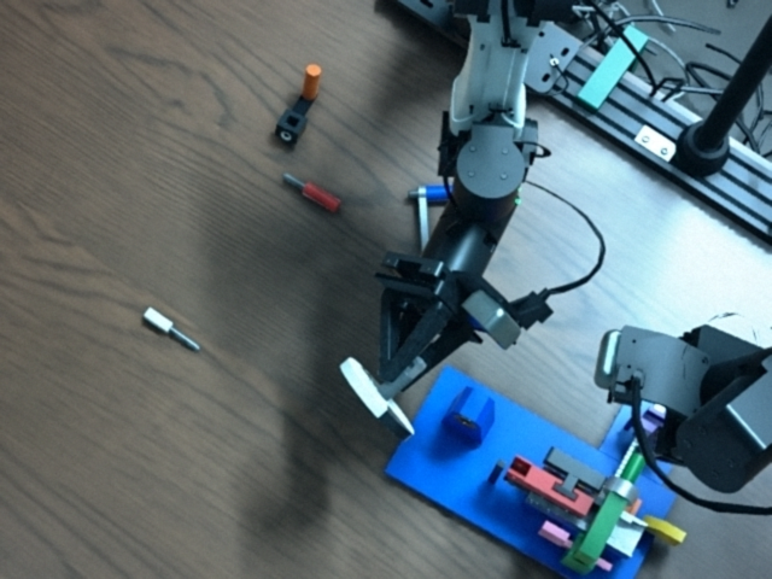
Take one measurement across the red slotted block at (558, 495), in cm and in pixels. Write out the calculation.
Real size ≈ 8.2 cm
Opposite edges: (509, 467), (587, 511)
Apparent size = √((587 - 509)² + (511 - 467)²) = 90 px
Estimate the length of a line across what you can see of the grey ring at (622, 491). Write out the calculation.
Real size ≈ 3.0 cm
Opposite edges: (606, 482), (636, 499)
Apparent size = √((636 - 606)² + (499 - 482)²) = 34 px
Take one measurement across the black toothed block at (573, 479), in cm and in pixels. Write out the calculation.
Real size ≈ 5.7 cm
Opposite edges: (542, 462), (598, 493)
Apparent size = √((598 - 542)² + (493 - 462)²) = 64 px
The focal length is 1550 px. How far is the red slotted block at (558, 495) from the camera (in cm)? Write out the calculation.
Depth = focal length · real size / apparent size = 1550 · 8.2 / 90 = 141.2 cm
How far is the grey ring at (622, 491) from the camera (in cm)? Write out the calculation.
Depth = focal length · real size / apparent size = 1550 · 3.0 / 34 = 136.8 cm
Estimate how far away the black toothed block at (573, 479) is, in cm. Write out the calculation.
Depth = focal length · real size / apparent size = 1550 · 5.7 / 64 = 138.0 cm
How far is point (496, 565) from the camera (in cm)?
144.9
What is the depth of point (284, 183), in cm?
155.1
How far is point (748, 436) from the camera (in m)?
0.981
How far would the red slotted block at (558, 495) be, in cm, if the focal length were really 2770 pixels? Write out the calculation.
Depth = focal length · real size / apparent size = 2770 · 8.2 / 90 = 252.4 cm
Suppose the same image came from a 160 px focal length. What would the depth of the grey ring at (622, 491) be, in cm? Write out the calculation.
Depth = focal length · real size / apparent size = 160 · 3.0 / 34 = 14.1 cm
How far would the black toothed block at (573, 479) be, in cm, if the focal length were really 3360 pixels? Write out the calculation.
Depth = focal length · real size / apparent size = 3360 · 5.7 / 64 = 299.2 cm
